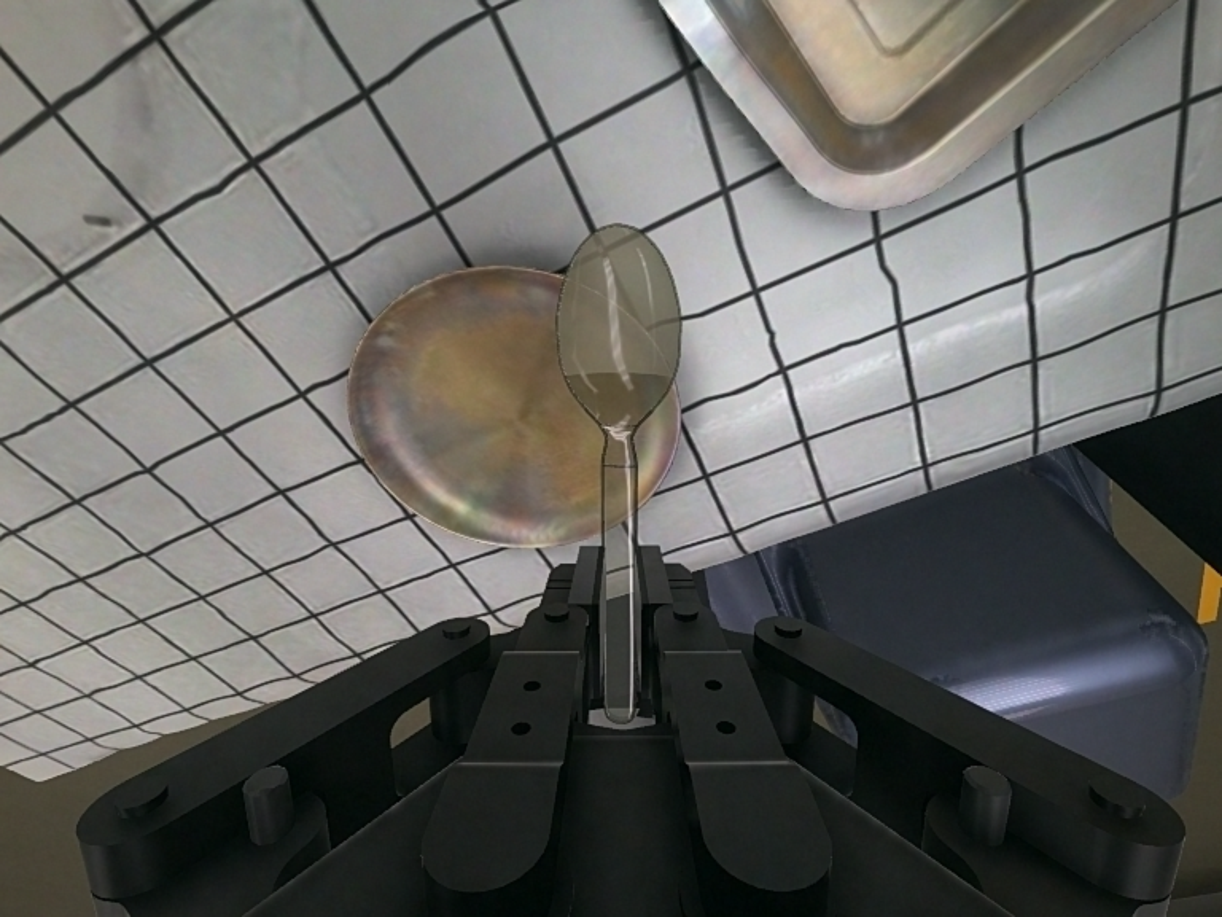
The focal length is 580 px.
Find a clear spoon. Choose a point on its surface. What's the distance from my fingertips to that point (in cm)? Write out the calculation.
Where the fingertips would meet: pixel (620, 591), depth ≈ 15.1 cm
Clear spoon: pixel (610, 381), depth ≈ 14.4 cm
Forward = object depth − fingertip depth = 14.4 − 15.1 = -0.7 cm
Right of the fingertips ≈ -0.3 cm
Down from the fingertips ≈ -5.4 cm
Distance = √(forward² + right² + down²) = √((-0.7)² + (-0.3)² + (-5.4)²) = 5.5 cm
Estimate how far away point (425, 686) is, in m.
0.095
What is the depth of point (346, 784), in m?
0.084
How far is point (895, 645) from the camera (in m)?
0.377
